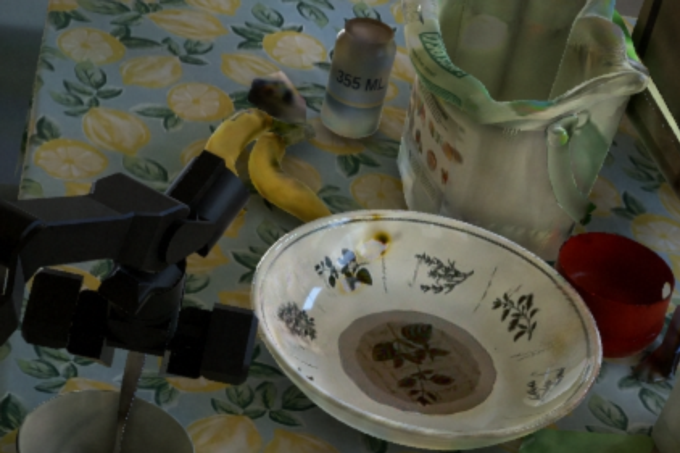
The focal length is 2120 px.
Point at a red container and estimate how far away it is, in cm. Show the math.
Position in the image: (632, 287)
Edge pixels: (591, 232), (652, 341)
Span in the image = sqrt((652 - 591)^2 + (341 - 232)^2) = 125 px
True span: about 13.1 cm
Depth = focal length * true span / span in the image = 2120 * 13.1 / 125 = 222.2 cm
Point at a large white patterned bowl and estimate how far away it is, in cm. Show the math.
Position in the image: (464, 353)
Edge pixels: (251, 288), (597, 374)
Span in the image = sqrt((597 - 251)^2 + (374 - 288)^2) = 357 px
True span: about 32.8 cm
Depth = focal length * true span / span in the image = 2120 * 32.8 / 357 = 194.8 cm
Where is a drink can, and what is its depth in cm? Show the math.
Position in the image: (356, 100)
Edge pixels: (345, 136), (372, 17)
Span in the image = sqrt((372 - 345)^2 + (136 - 17)^2) = 122 px
True span: about 13.1 cm
Depth = focal length * true span / span in the image = 2120 * 13.1 / 122 = 227.6 cm
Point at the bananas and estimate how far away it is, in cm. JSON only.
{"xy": [289, 199], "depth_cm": 214.0}
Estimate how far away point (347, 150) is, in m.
2.292
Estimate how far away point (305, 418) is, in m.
1.916
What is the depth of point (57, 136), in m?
2.201
